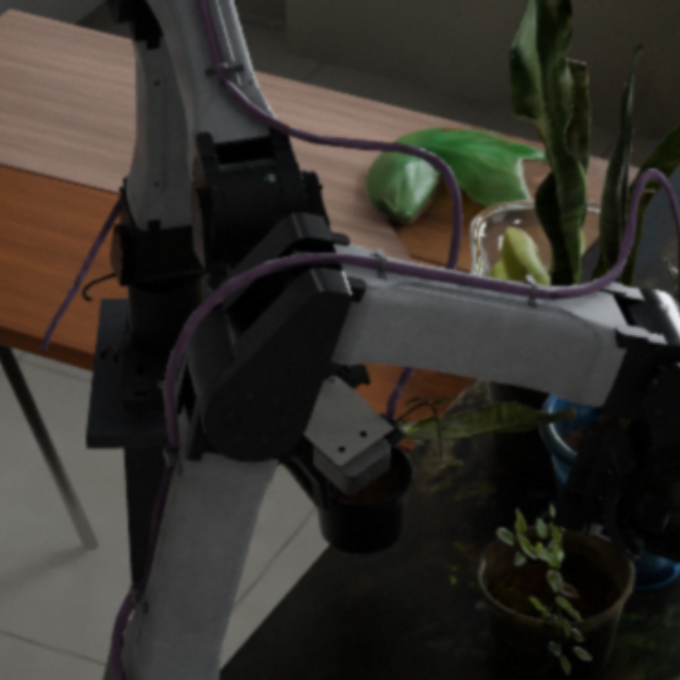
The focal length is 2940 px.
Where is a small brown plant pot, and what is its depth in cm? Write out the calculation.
Location: (583, 585)
Edges: (475, 579), (617, 627)
Apparent size = sqrt((617 - 475)**2 + (627 - 579)**2) = 150 px
Real size ~ 10.6 cm
Depth = focal length * real size / apparent size = 2940 * 10.6 / 150 = 207.8 cm
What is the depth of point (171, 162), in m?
2.29
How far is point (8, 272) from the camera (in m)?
3.06
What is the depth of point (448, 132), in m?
3.23
